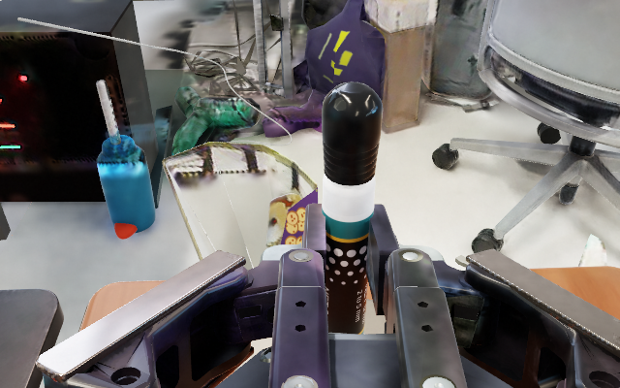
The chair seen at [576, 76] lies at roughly 1259 millimetres from the camera.
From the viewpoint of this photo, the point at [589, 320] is 139 millimetres away.
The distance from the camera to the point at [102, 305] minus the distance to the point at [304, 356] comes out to 257 millimetres.
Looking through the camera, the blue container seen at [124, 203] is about 1588 millimetres away.
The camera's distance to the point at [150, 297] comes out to 147 millimetres.
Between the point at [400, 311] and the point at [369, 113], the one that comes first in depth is the point at [400, 311].
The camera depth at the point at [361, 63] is 1989 millimetres.
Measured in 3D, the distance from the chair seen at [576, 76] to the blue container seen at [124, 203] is 1098 millimetres.
